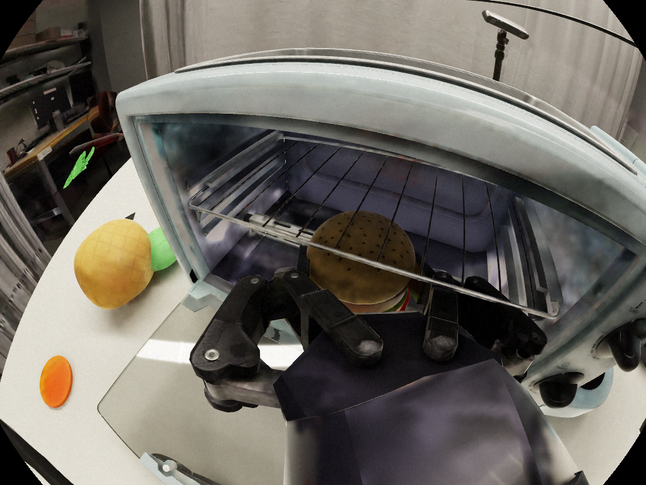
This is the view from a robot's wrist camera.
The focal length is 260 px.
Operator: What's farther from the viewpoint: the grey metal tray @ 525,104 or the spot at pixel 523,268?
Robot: the spot at pixel 523,268
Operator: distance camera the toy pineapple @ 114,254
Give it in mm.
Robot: 179 mm
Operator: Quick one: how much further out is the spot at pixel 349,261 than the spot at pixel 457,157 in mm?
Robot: 68 mm
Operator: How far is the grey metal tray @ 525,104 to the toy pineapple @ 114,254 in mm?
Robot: 288 mm
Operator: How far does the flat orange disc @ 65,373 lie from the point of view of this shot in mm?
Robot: 141 mm
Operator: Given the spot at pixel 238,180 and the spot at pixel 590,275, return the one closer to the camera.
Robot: the spot at pixel 590,275
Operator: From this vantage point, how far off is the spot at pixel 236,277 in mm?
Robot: 219 mm
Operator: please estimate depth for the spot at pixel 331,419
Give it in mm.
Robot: 43 mm
